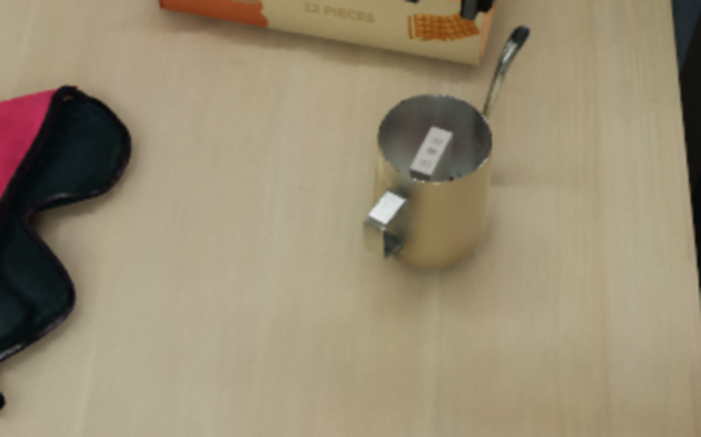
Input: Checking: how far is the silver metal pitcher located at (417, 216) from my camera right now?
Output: It's 703 millimetres away.
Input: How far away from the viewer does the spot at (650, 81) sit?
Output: It's about 825 millimetres away.
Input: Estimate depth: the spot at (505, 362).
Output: Roughly 708 millimetres from the viewpoint.
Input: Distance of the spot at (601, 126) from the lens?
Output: 804 millimetres.
